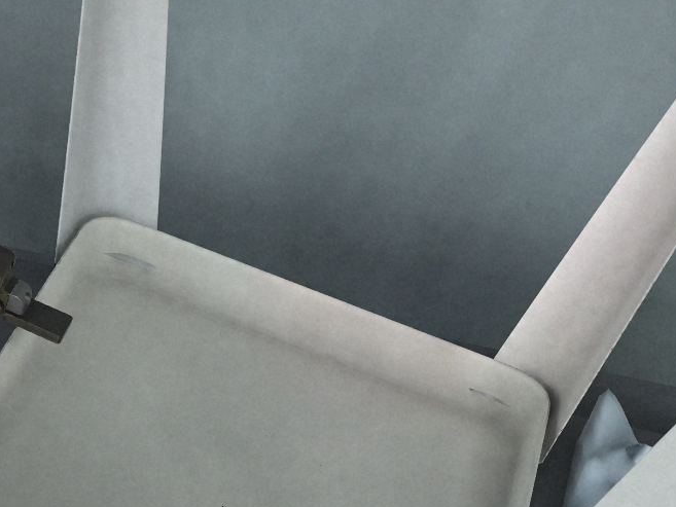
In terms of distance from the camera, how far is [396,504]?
117.9 centimetres

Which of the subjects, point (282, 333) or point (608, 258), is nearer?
point (608, 258)

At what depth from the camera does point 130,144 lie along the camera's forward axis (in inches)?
48.57

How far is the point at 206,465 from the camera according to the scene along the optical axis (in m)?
1.158

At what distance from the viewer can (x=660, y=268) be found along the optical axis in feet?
3.730

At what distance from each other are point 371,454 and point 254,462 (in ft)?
0.275

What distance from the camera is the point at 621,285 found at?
119.2 cm

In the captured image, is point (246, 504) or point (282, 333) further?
point (282, 333)

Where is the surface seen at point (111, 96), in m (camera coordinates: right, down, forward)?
(-0.150, -0.105, 1.219)

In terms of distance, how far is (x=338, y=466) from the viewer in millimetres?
1191

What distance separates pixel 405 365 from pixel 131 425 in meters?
0.206

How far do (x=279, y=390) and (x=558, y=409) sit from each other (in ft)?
0.613

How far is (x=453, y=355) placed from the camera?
4.114 ft

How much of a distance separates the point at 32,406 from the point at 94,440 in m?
0.045

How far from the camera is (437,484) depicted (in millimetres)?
1205

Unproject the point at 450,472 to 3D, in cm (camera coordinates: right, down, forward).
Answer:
(7.4, 14.4, 121.7)
